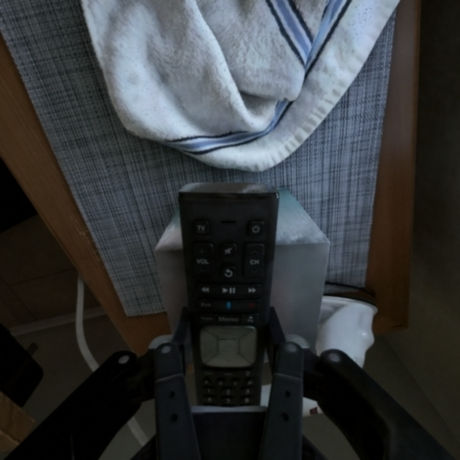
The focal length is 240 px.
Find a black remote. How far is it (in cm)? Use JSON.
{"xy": [223, 284], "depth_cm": 12.9}
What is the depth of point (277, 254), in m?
0.152
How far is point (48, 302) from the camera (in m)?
1.110
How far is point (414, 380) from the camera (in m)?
0.538
